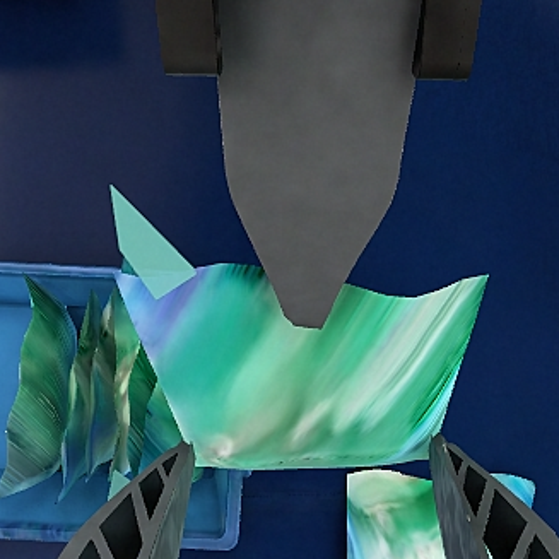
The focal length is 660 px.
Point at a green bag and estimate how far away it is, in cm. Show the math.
Location: (277, 383)
Opposite edges: (131, 320), (449, 396)
Apparent span = √((449 − 131)² + (396 − 320)²) = 327 px
Real span ≈ 7.0 cm
Distance = focal length × real span / apparent span = 660 × 7.0 / 327 = 14.1 cm
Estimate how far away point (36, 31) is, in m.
0.30
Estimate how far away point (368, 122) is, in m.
0.09
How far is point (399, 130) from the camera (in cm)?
9.0
